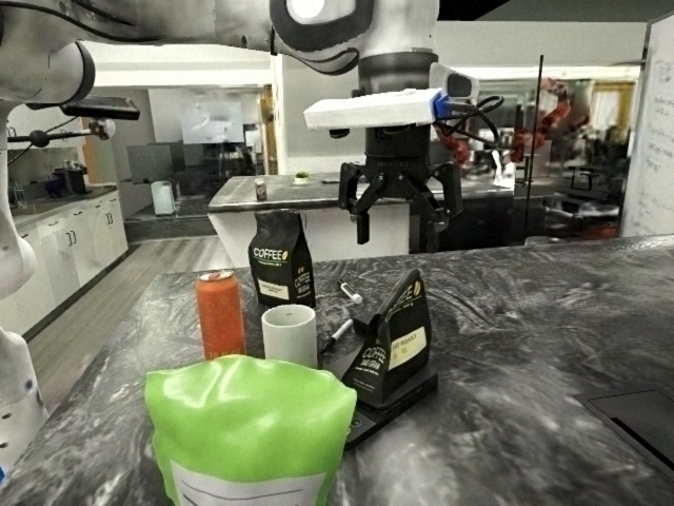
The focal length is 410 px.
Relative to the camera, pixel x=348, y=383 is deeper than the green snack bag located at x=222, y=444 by 27 cm.
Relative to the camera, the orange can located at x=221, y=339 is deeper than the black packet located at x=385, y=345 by 12 cm.
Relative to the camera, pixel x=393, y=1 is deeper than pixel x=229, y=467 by 12 cm.
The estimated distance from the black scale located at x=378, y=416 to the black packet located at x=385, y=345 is 9 cm.
